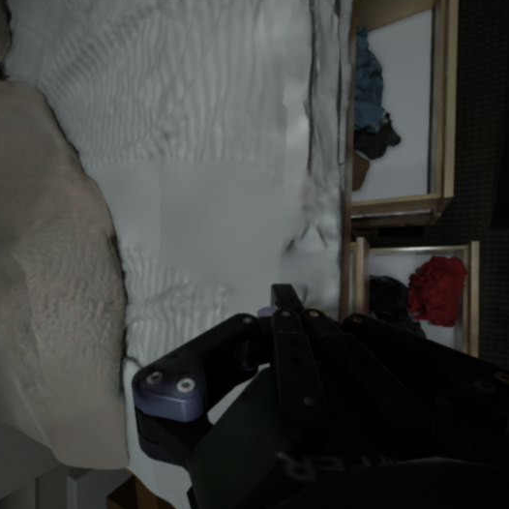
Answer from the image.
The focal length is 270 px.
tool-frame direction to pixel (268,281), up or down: Down.
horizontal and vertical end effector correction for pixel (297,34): Right by 71 millimetres, up by 261 millimetres.
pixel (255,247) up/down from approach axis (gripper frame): Down by 35 millimetres.
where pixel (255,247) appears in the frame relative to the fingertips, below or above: Above.
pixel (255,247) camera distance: 421 millimetres.
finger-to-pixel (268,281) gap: 253 millimetres.
